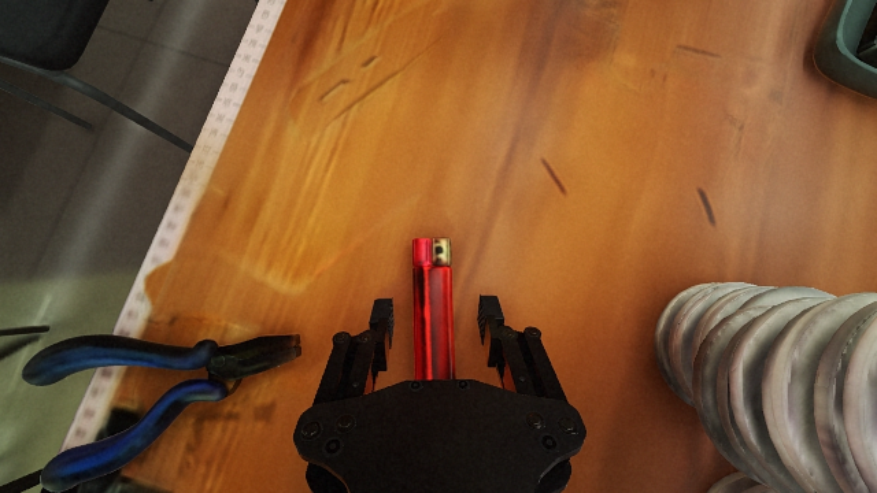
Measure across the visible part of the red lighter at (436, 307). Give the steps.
Real size ≈ 2.1 cm
Opposite edges: (412, 309), (453, 307)
Size in the image = √((453 − 412)² + (309 − 307)²) = 41 px
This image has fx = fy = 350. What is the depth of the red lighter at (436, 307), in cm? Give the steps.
Depth = focal length × real size / size in the image = 350 × 2.1 / 41 = 17.9 cm
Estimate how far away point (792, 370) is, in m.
0.102
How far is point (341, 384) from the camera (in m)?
0.145
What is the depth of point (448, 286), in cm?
18.2
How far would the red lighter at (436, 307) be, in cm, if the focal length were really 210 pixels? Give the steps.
Depth = focal length × real size / size in the image = 210 × 2.1 / 41 = 10.8 cm
